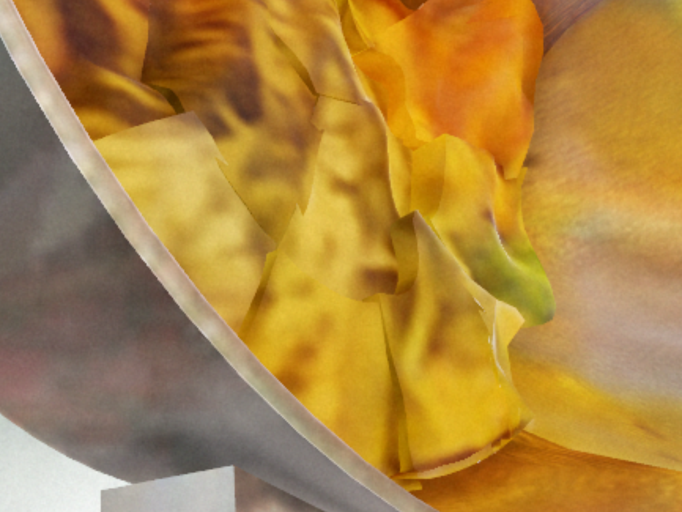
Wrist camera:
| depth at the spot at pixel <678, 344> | 25 cm. |
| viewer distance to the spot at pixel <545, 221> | 26 cm. |
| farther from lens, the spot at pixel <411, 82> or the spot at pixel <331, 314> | The spot at pixel <411, 82>. |
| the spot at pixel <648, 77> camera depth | 25 cm. |
